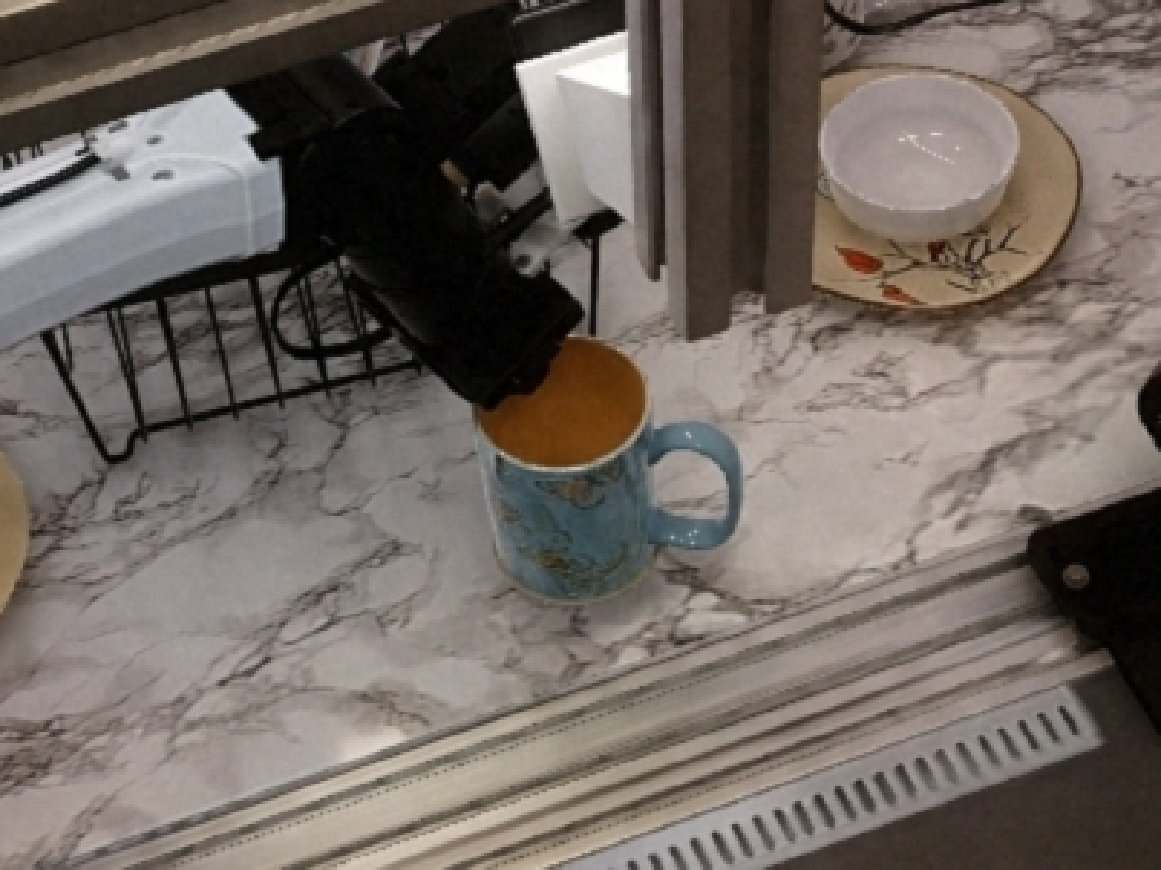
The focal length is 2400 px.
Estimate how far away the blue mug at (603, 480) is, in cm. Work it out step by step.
Physical size ≈ 11.1 cm
Edges: (550, 373), (648, 570)
Size in pixels = √((648 − 550)² + (570 − 373)²) = 220 px
Depth = focal length × physical size / size in pixels = 2400 × 11.1 / 220 = 121.1 cm
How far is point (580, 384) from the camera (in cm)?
118.9
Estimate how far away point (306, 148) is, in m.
0.925
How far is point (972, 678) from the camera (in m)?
1.205
